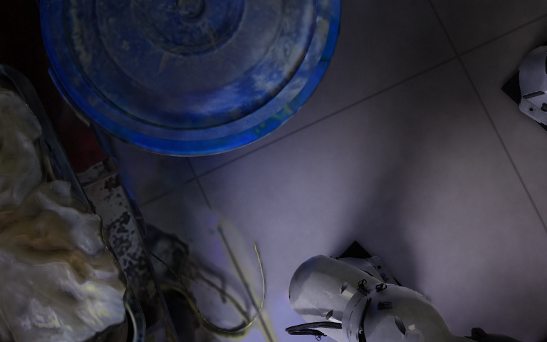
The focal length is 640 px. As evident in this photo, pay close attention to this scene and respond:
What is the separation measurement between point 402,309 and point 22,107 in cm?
42.8

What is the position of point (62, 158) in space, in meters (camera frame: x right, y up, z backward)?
(-0.176, 0.010, -0.532)

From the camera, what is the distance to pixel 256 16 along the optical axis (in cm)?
91.3

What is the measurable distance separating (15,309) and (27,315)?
0.012 metres

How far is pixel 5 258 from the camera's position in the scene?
498 millimetres

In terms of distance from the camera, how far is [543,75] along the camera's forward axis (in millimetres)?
1231

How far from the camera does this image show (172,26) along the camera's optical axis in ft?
3.095

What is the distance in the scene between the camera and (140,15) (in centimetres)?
92.6

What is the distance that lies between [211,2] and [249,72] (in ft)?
0.419

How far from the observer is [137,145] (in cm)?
91.8

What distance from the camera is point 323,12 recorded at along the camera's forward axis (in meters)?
0.921

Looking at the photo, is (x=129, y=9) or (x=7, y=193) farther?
(x=129, y=9)

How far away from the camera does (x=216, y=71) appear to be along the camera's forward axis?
909 millimetres

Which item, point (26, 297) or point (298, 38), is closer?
point (26, 297)

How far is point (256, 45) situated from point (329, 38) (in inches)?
4.19

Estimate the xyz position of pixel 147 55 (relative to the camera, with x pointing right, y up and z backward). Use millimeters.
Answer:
(-181, 164, -913)
